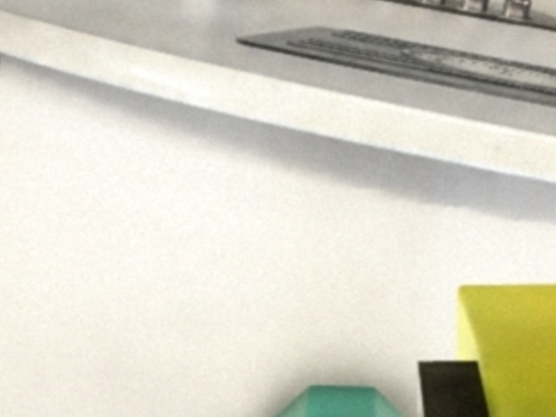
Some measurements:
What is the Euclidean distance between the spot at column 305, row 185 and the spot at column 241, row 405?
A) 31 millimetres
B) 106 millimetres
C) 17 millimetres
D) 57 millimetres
D)
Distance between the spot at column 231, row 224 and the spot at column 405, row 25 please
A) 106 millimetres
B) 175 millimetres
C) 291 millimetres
B)
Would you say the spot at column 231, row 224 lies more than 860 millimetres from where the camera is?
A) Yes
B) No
B)
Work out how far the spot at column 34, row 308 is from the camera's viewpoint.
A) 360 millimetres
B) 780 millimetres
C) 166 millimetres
A)
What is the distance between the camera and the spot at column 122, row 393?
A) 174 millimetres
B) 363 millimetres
B)
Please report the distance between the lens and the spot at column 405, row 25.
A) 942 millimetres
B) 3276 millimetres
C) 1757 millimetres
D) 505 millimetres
D)
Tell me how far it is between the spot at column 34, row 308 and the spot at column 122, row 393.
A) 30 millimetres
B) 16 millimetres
A)
